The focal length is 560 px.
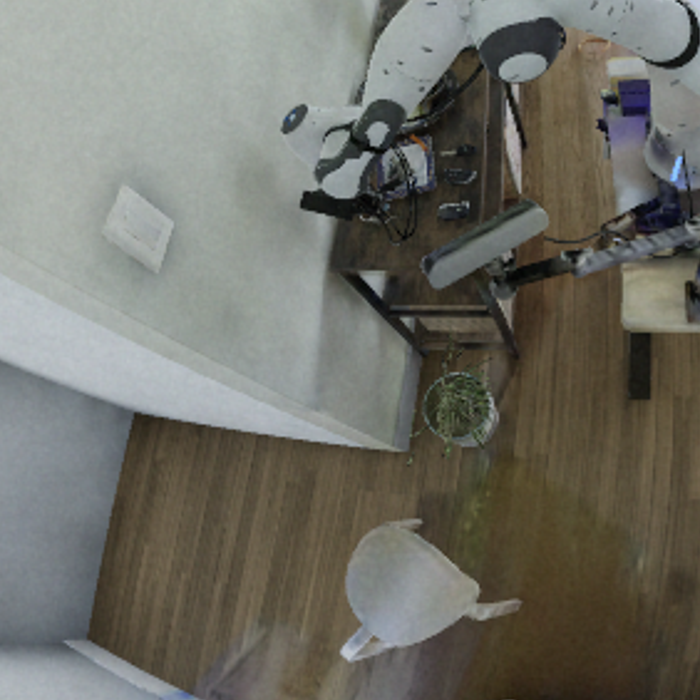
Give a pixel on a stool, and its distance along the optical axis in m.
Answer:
(420, 594), 1.262 m

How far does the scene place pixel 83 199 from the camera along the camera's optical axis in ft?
2.25

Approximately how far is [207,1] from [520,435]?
150.5 cm

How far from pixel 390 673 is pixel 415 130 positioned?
1655 millimetres

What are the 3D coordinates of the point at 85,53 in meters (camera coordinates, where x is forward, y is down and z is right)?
(0.652, -0.414, -0.373)

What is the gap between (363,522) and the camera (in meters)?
1.87

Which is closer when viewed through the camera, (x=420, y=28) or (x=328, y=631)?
(x=420, y=28)

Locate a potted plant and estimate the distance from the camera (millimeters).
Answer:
[450, 420], 1498 millimeters

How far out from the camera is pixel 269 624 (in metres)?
1.87

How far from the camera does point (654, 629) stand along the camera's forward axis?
1.38 m

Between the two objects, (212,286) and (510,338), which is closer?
(212,286)

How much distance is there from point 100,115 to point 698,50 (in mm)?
881

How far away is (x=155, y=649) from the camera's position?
6.597 feet

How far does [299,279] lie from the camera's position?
4.006ft

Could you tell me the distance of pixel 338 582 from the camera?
1828 millimetres

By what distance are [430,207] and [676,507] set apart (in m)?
1.16

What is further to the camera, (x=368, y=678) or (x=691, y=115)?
(x=368, y=678)

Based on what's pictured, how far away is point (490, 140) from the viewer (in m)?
1.64

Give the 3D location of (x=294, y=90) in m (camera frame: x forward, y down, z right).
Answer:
(1.163, -0.581, -0.122)
